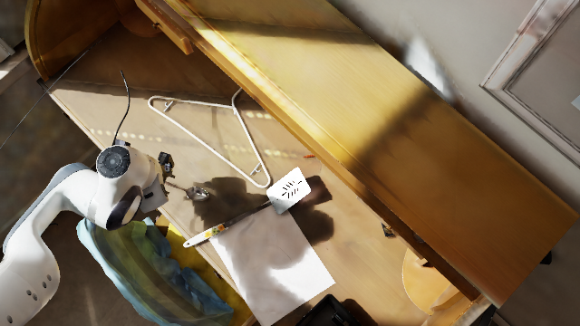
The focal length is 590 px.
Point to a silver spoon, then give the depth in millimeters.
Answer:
(190, 192), 1574 millimeters

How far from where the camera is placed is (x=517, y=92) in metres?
1.01

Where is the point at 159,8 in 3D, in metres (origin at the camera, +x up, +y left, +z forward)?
(0.348, 0.293, 1.328)

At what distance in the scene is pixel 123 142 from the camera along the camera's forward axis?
1374 millimetres

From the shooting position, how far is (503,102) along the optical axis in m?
1.05

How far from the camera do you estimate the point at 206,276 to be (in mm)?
1769

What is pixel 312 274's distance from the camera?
150.4cm

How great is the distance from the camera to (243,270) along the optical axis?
1.51 metres

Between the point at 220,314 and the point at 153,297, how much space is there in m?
0.23

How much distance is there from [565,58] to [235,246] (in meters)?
0.94

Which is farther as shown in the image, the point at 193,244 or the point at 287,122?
the point at 193,244

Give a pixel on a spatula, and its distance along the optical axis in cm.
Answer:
(283, 200), 154.6 cm

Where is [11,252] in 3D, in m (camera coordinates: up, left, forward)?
(-0.163, 0.508, 1.074)

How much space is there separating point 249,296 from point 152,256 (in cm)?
44.4

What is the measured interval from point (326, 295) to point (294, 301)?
3.70 inches

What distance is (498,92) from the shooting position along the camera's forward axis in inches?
40.97

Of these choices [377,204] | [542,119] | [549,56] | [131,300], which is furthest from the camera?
[131,300]

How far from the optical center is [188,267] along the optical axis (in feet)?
5.85

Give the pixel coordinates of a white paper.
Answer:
(276, 250)

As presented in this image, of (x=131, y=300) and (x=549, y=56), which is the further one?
(x=131, y=300)
